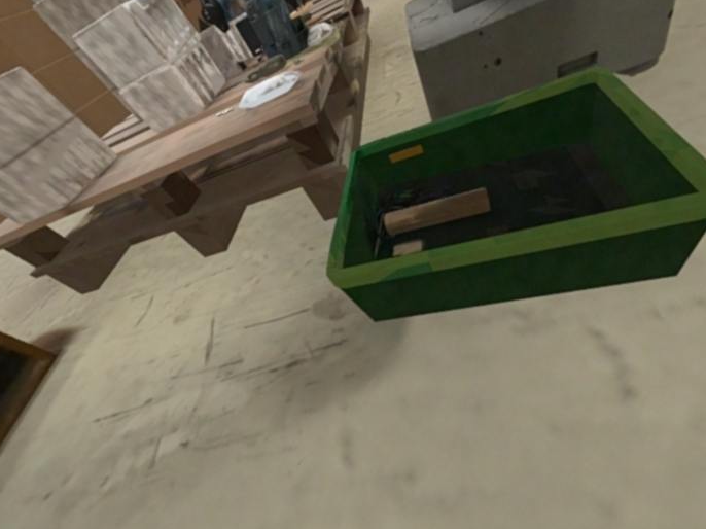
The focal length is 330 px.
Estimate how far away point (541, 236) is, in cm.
37.7
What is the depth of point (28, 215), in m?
0.804
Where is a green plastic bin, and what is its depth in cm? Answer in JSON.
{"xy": [674, 194], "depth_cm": 40.9}
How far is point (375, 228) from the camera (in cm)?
65.3
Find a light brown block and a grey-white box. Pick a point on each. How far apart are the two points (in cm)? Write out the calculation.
Light brown block: at (461, 203), depth ≈ 55.4 cm
Grey-white box: at (155, 40), depth ≈ 79.6 cm
Difference across the image ≈ 80.6 cm
Depth difference = 79.6 - 55.4 = 24.2 cm
Straight-line distance = √(difference across the image² + depth difference²) = √(80.6² + 24.2²) = 84.2 cm
